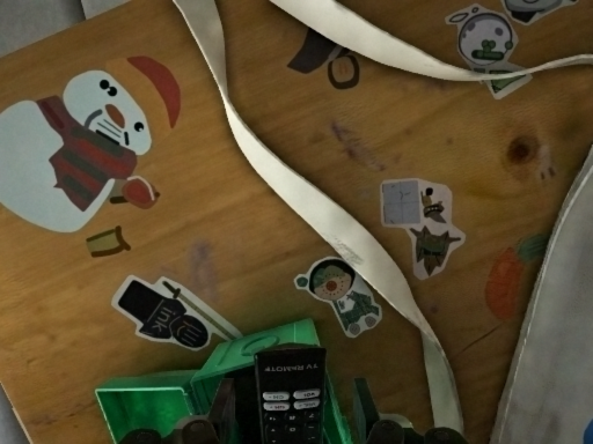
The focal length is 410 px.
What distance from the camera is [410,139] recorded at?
0.270m

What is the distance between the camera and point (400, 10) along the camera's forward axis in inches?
10.27

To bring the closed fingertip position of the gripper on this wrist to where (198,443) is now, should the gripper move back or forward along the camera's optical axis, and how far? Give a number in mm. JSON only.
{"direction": "back", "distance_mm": 60}

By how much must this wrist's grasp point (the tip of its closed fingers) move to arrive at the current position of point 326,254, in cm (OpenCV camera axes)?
(2.2, -6.3, 7.4)

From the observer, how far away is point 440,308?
0.283 m

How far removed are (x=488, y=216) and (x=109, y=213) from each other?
0.257 meters

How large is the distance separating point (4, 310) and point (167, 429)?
0.464 feet

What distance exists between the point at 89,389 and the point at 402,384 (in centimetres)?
22.3

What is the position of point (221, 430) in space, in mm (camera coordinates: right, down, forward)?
(-30, 85, 166)

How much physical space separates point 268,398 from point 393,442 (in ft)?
0.298

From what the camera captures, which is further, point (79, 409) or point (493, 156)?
point (79, 409)

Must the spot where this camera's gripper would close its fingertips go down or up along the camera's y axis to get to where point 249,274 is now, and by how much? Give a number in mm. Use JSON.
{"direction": "up", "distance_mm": 49}

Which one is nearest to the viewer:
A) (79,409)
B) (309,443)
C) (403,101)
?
(309,443)

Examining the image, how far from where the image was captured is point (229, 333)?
285mm

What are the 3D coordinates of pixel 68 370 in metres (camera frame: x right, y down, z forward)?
(-0.161, 0.105, 0.288)

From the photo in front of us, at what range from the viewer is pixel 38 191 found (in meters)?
0.274

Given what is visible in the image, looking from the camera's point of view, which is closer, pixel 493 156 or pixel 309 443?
pixel 309 443

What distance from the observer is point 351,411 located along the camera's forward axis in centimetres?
29.2

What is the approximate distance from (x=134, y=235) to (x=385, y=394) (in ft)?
0.683

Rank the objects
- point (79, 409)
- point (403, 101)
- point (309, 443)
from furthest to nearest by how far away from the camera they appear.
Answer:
point (79, 409) → point (403, 101) → point (309, 443)

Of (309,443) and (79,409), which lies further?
(79,409)

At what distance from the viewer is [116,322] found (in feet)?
0.933

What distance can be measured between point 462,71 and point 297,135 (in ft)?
0.350

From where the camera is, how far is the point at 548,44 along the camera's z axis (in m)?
0.263

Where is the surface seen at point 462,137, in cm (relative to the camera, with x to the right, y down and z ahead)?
(11.0, -5.6, 27.0)

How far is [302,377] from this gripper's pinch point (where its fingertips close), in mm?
11

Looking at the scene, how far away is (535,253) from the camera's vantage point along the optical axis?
0.279m
